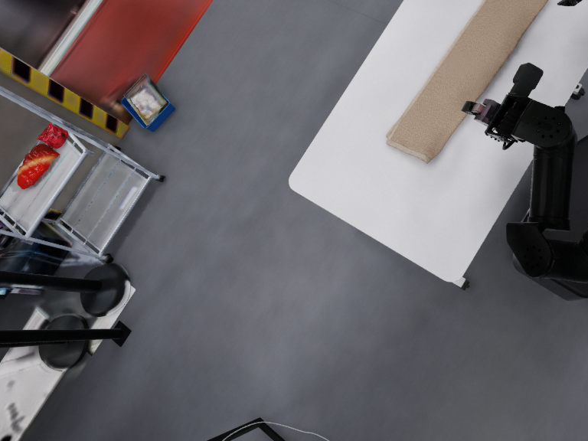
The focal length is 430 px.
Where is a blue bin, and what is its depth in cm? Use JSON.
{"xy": [151, 104], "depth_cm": 250.8}
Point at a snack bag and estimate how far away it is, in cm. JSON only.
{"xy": [36, 163], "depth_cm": 204.1}
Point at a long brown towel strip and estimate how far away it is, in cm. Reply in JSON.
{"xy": [502, 28], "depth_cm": 131.1}
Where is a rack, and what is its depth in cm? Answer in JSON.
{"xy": [125, 199], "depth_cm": 240.6}
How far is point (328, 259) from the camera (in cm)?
212.0
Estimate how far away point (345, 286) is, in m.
2.07
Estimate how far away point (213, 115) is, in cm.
249.1
